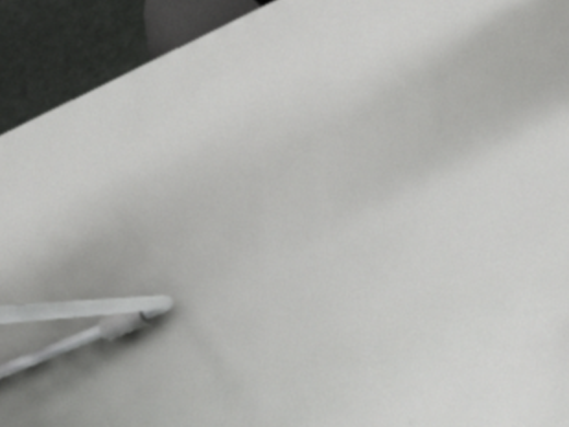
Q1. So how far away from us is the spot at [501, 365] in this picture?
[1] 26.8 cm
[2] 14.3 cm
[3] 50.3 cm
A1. [1] 26.8 cm

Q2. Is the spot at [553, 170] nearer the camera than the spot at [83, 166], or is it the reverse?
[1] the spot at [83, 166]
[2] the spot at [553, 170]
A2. [2] the spot at [553, 170]

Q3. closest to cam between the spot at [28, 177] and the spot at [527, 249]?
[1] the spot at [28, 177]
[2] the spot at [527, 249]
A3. [2] the spot at [527, 249]

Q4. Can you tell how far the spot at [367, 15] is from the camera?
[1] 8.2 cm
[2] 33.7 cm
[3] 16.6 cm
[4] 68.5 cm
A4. [2] 33.7 cm

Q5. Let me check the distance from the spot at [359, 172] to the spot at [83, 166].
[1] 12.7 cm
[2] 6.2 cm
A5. [1] 12.7 cm

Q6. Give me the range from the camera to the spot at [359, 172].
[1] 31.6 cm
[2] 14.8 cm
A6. [1] 31.6 cm

